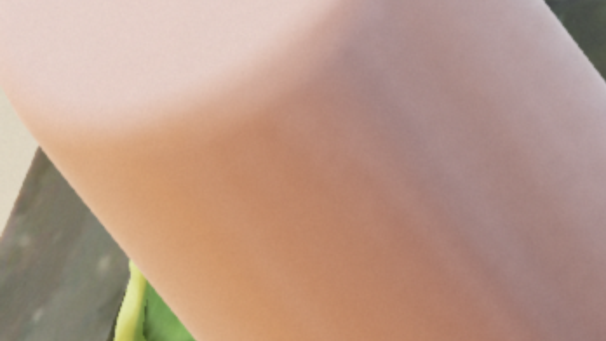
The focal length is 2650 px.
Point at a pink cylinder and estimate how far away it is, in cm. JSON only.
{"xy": [206, 117], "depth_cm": 33.5}
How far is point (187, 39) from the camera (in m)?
0.341
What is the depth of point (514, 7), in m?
0.367
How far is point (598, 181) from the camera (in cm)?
37.9
